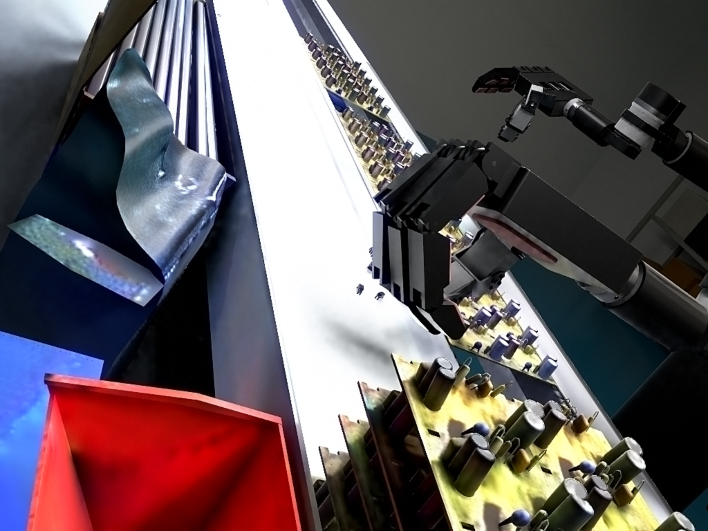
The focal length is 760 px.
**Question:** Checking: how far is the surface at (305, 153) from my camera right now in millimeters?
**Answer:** 954

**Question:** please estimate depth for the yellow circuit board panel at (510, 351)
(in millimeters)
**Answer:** 772

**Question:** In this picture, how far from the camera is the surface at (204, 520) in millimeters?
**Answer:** 428

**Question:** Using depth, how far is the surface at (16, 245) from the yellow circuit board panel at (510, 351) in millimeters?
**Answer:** 470

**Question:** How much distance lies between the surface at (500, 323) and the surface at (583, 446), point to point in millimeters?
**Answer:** 444

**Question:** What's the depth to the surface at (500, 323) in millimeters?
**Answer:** 850

